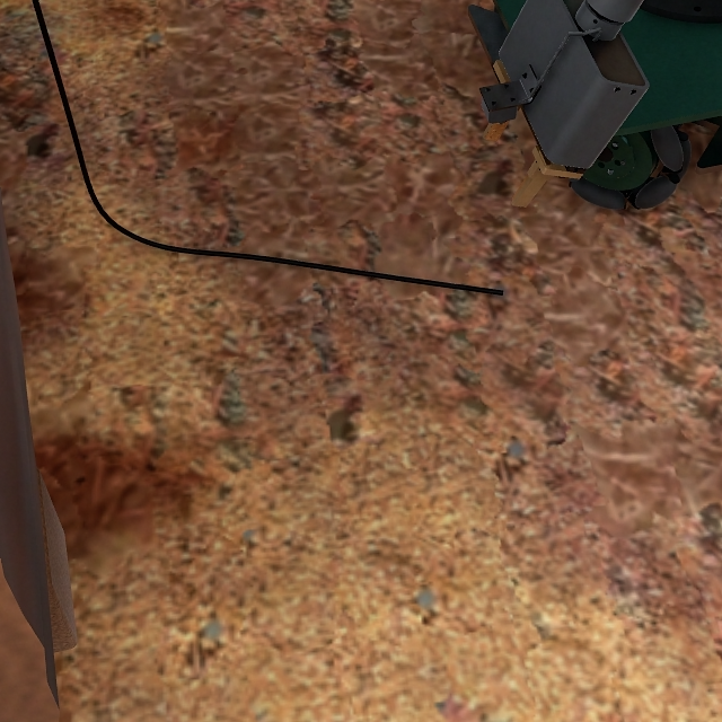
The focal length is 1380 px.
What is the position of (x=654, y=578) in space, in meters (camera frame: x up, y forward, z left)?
(-0.222, 1.407, -0.301)

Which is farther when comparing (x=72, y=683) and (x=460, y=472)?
(x=460, y=472)

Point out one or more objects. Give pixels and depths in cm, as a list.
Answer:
- black power cord (87,179): 157.4 cm

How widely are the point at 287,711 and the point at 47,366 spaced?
50.5 centimetres

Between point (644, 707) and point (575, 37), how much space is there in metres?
0.650

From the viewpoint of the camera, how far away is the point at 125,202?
5.659ft

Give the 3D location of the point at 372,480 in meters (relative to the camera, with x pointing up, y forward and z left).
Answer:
(-0.128, 1.481, -0.013)

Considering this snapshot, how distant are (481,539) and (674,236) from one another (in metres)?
0.488

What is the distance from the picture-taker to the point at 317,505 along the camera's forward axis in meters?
1.464

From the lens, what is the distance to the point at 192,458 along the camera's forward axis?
150.1cm

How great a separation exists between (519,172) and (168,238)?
0.450m

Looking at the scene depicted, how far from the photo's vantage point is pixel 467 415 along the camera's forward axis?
152.8 centimetres

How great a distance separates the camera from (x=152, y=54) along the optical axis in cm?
188.4

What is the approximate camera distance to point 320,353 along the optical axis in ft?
5.189

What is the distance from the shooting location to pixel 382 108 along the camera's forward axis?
71.43 inches

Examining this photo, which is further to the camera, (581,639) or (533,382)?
(533,382)

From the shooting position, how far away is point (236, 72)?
1.860m

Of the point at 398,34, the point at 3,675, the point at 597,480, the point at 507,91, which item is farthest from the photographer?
the point at 398,34
